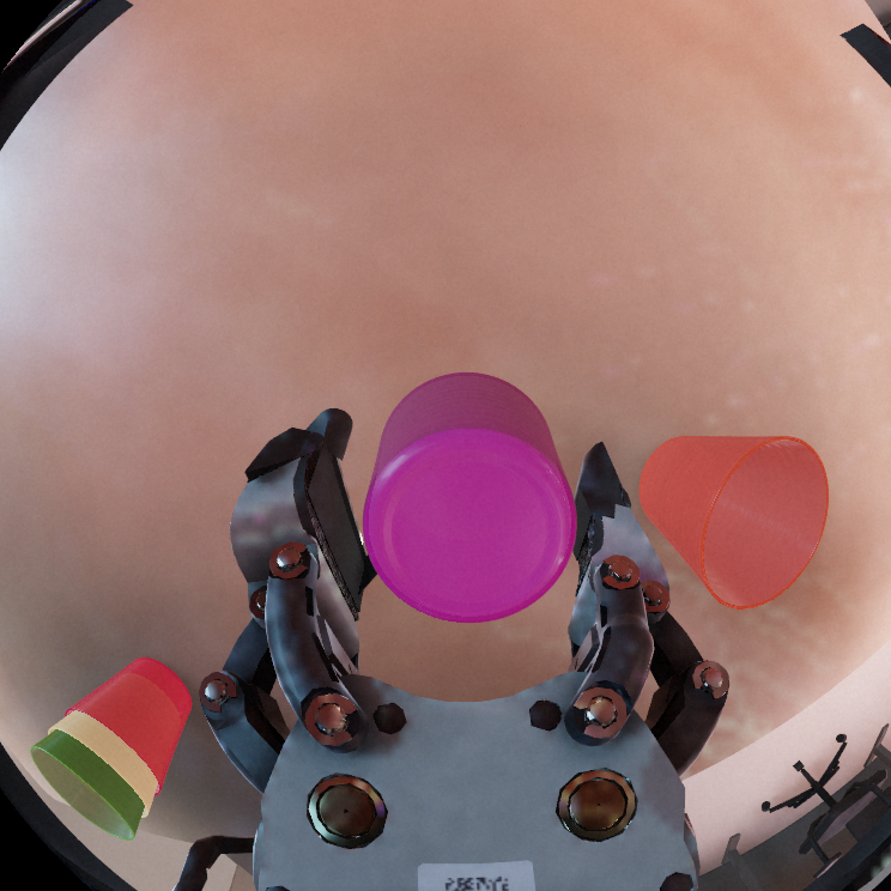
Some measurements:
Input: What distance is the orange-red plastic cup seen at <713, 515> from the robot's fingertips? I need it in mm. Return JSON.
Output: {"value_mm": 168}
